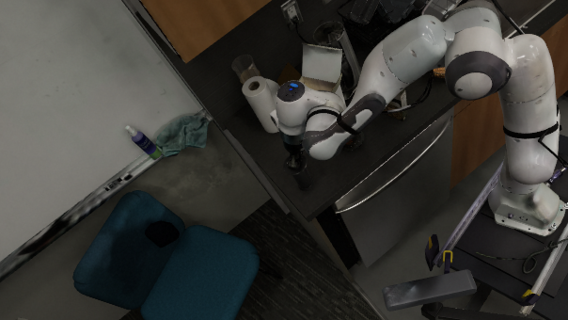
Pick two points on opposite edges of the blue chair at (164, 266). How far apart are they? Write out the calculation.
Real size ~ 64.7 cm
Edges: (97, 235), (242, 303)
Apparent size = sqrt((242 - 97)**2 + (303 - 235)**2) = 160 px
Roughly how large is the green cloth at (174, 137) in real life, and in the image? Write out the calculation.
Real size ~ 21.8 cm
Edges: (156, 143), (207, 127)
Apparent size = sqrt((207 - 156)**2 + (143 - 127)**2) = 53 px
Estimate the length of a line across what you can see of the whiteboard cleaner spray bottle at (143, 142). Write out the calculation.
Real size ~ 18.7 cm
Edges: (126, 126), (159, 157)
Apparent size = sqrt((159 - 126)**2 + (157 - 126)**2) = 45 px
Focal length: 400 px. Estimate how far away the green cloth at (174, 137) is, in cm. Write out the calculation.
Distance from the camera = focal length * real size / apparent size = 400 * 21.8 / 53 = 164.5 cm
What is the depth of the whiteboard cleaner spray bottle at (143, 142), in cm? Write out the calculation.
Distance from the camera = focal length * real size / apparent size = 400 * 18.7 / 45 = 166.2 cm
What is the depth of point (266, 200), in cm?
247.7
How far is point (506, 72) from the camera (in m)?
0.77
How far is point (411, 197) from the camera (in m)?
1.78
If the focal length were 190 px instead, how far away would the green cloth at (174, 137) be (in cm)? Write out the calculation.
Distance from the camera = focal length * real size / apparent size = 190 * 21.8 / 53 = 78.2 cm
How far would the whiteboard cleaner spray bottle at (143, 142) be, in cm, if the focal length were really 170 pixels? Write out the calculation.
Distance from the camera = focal length * real size / apparent size = 170 * 18.7 / 45 = 70.6 cm
